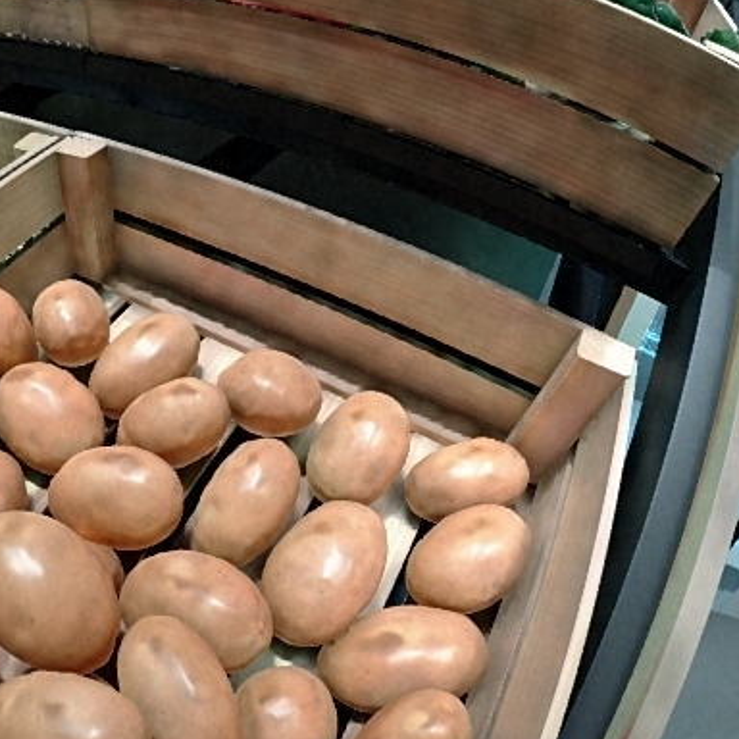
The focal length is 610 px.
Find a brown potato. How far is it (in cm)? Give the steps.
Pixel: (104, 514)
Endpoints: (115, 446), (115, 550)
Apparent size = 550 - 446 = 104 px
Actual size ≈ 6.0 cm
Depth = focal length · actual size / apparent size = 610 · 6.0 / 104 = 35.2 cm
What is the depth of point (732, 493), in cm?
23.6
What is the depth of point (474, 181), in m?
0.341
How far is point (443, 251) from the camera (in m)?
0.831
